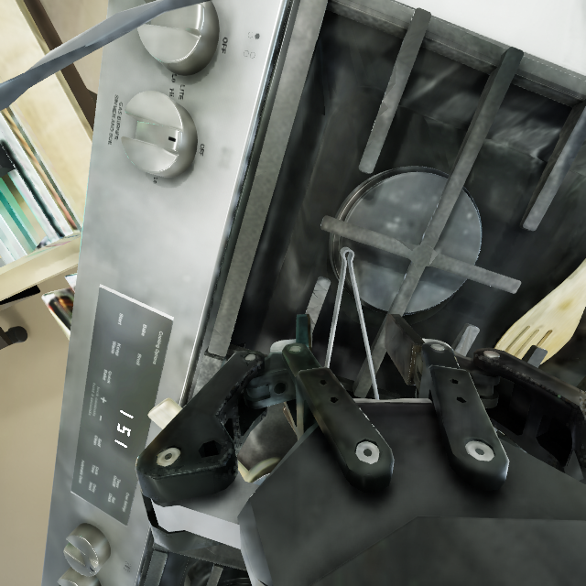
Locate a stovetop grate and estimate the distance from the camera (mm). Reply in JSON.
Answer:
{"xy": [384, 13], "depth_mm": 168}

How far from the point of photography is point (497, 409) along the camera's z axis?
11.6cm

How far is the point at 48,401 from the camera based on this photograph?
136.1cm

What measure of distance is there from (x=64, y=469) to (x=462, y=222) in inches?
18.66

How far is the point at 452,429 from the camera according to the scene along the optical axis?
7.2 centimetres

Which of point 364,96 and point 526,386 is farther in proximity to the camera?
point 364,96

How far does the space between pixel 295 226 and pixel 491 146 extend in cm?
16.8

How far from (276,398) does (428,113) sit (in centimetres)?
23.8

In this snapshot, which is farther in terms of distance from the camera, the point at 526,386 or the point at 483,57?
the point at 483,57

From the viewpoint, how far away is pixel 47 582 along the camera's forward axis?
37.9cm

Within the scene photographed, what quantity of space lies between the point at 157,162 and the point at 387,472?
8.78 inches

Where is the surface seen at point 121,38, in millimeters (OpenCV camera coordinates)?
(-125, -185, 208)

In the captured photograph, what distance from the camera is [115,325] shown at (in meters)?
0.262

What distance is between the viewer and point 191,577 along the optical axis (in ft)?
1.213

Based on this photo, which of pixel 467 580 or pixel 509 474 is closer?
pixel 467 580

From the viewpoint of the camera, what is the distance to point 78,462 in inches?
12.34

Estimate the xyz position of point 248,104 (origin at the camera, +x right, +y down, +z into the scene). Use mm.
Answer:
(-30, -127, 194)

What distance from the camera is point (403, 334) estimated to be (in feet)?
0.452

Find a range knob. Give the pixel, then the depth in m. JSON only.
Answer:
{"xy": [162, 124], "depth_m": 0.195}
